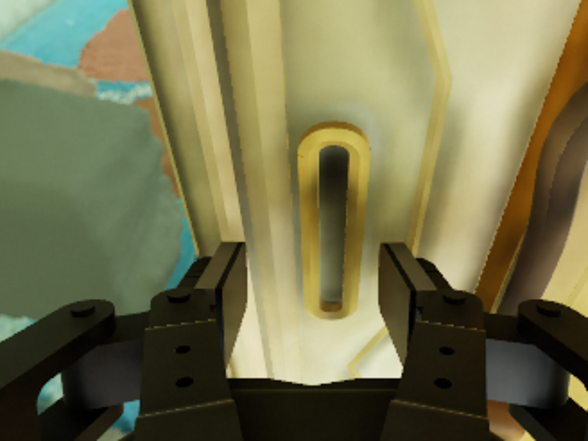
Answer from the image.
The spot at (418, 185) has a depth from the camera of 5.4 inches.
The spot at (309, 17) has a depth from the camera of 4.1 inches.
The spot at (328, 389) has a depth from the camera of 3.3 inches.
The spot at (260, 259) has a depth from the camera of 6.4 inches.
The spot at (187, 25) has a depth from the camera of 4.2 inches.
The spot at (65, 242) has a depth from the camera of 5.9 inches.
